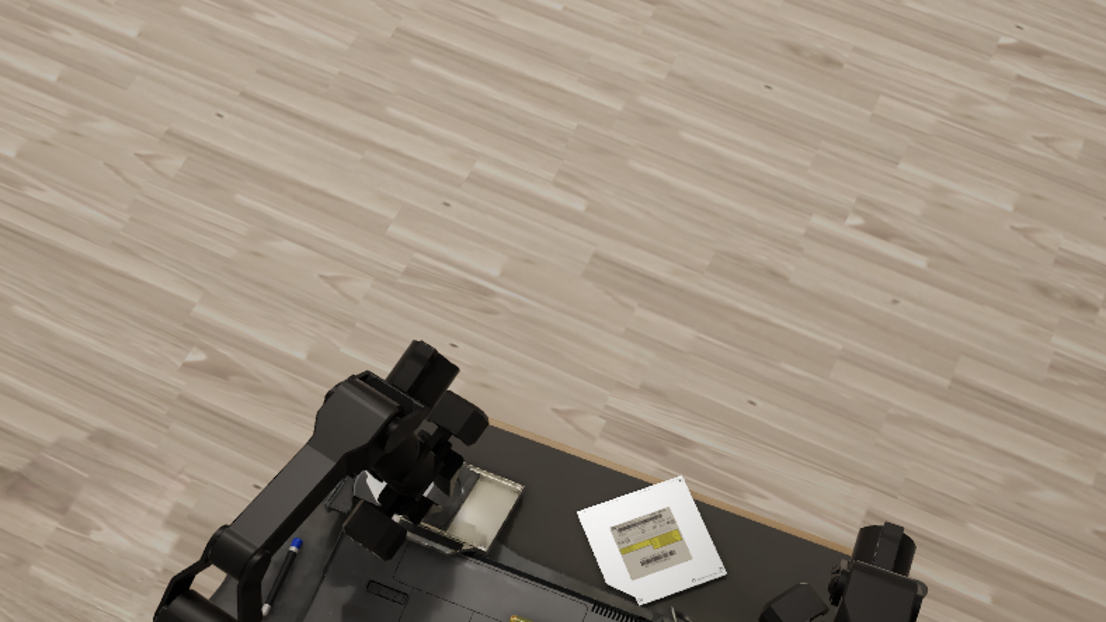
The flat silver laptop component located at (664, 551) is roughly 0.4 ft across.
